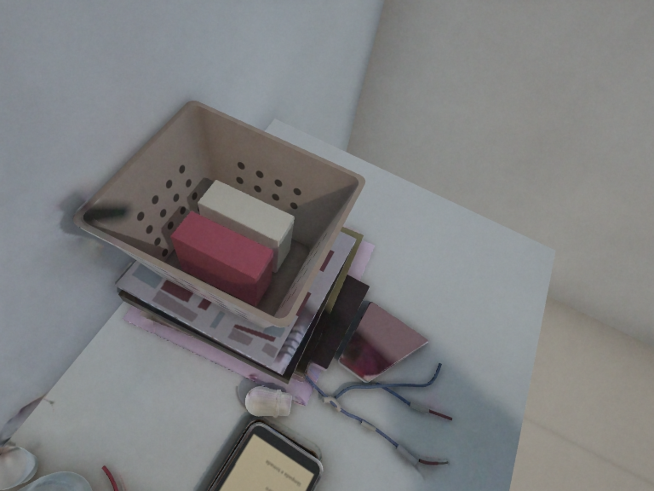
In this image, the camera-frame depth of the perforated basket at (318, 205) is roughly four hundred twenty-seven millimetres.
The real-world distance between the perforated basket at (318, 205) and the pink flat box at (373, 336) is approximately one hundred sixty-four millimetres.
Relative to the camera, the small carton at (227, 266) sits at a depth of three hundred seventy-four millimetres.
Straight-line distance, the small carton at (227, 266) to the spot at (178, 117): one hundred fifty-one millimetres.
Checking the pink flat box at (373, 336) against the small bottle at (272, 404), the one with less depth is the small bottle.
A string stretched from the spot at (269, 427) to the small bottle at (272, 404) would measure twenty-one millimetres.
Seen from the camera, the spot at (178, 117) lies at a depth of three hundred ninety millimetres.
